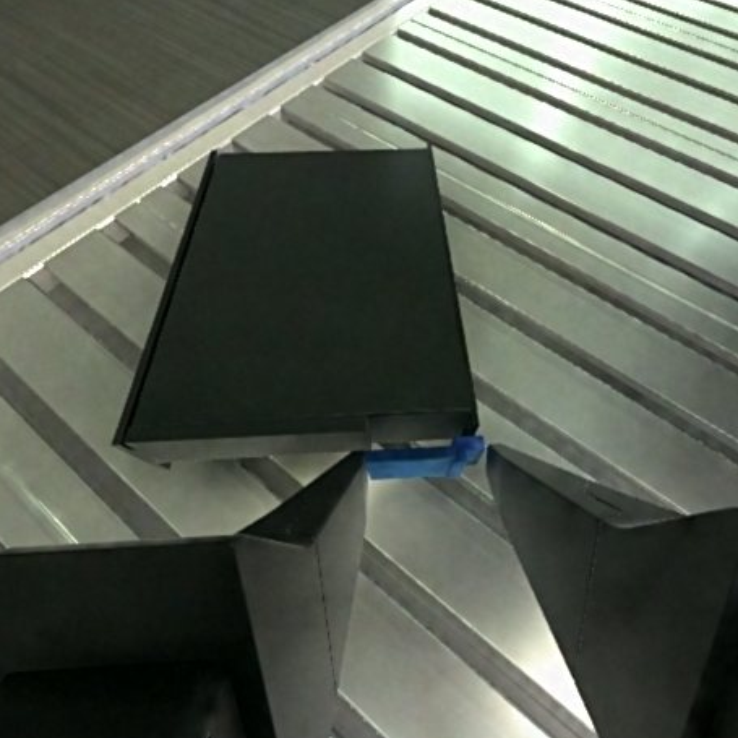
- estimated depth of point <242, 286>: 0.14 m
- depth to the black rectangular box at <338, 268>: 0.14 m
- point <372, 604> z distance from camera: 0.11 m
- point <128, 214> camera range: 0.21 m
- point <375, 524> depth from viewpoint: 0.13 m
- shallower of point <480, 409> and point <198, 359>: point <198, 359>
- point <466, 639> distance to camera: 0.12 m
